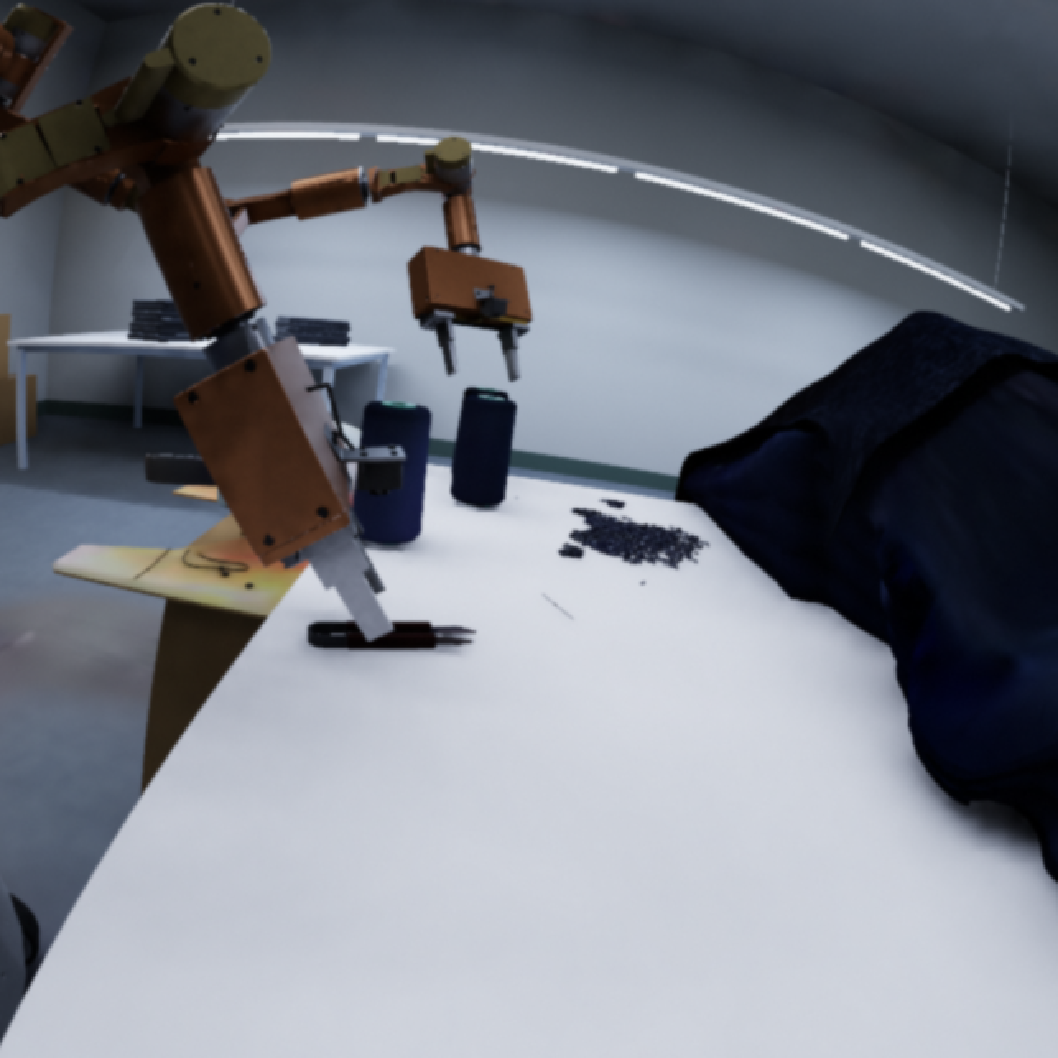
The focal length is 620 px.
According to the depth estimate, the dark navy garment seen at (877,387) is 51.8 cm from the camera.
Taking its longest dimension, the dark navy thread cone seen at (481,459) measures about 11.7 cm.
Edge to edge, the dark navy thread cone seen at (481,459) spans 5.6 cm.
